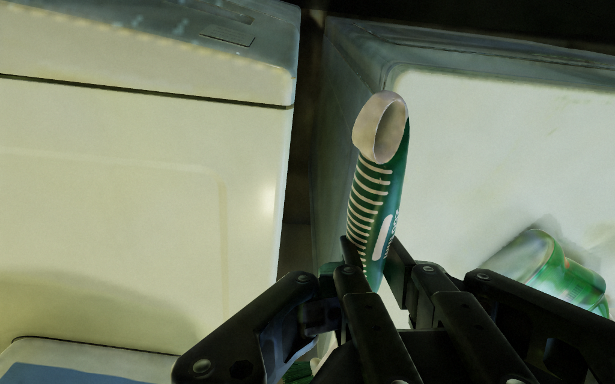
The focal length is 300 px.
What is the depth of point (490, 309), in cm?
10.9
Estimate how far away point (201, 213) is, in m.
0.230
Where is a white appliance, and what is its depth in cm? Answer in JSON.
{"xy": [423, 41], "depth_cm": 48.7}
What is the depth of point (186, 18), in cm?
20.2
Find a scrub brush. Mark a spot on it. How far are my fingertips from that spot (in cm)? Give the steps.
Where the fingertips would meet: at (366, 251), depth ~ 16.4 cm
Scrub brush: at (375, 221), depth ~ 13.5 cm
Ahead = object depth - fingertip depth = 13.5 - 16.4 = -2.9 cm
Right of the fingertips ~ -0.2 cm
Down from the fingertips ~ -1.9 cm
Total distance = sqrt(ahead**2 + right**2 + down**2) = sqrt((-2.9)**2 + (-0.2)**2 + (-1.9)**2) = 3.5 cm
